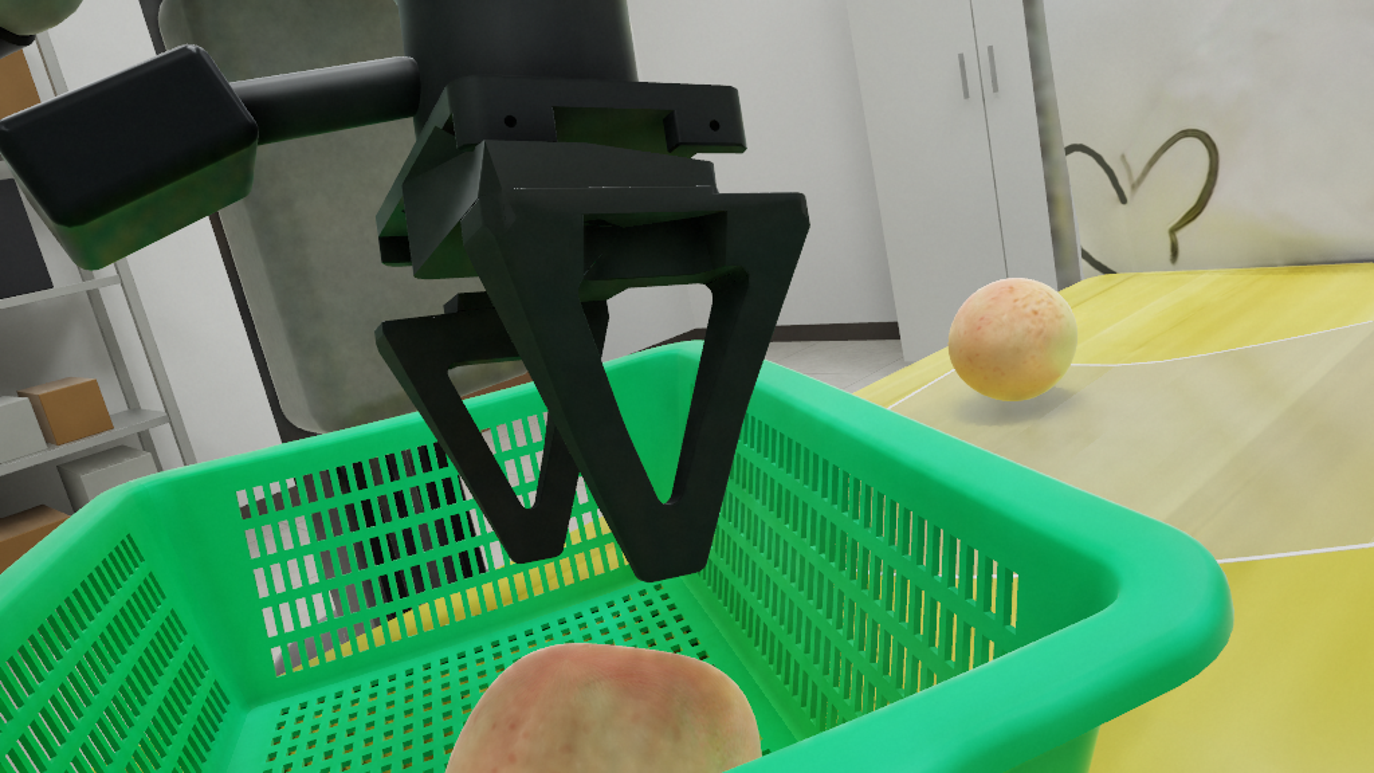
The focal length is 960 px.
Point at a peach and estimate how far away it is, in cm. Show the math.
Pixel: (1002, 360)
Endpoints: (954, 319), (1073, 359)
Span in the image = sqrt((1073 - 954)^2 + (359 - 319)^2) = 126 px
Physical span: about 7.3 cm
Distance from the camera = focal length * physical span / span in the image = 960 * 7.3 / 126 = 55.6 cm
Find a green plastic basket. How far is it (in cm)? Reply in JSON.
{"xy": [168, 635], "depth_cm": 37.2}
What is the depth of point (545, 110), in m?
0.187
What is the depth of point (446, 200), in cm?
20.0
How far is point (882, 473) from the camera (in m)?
0.254
